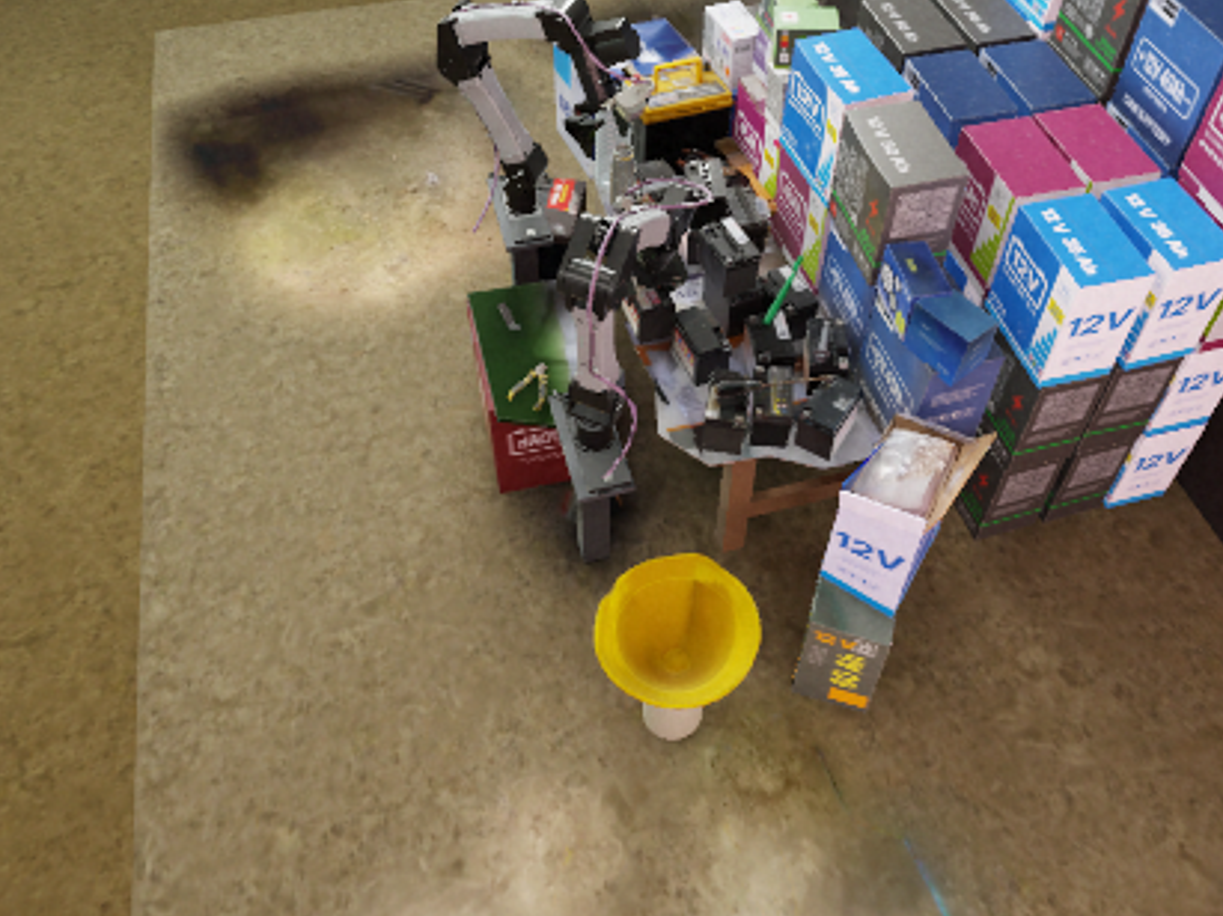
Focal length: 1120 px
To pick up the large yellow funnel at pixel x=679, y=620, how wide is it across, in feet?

0.8

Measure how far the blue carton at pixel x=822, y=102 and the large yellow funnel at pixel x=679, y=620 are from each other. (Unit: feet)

3.0

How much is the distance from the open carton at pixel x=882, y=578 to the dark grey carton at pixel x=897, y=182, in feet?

2.0

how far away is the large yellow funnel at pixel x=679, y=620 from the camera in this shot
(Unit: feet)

6.0

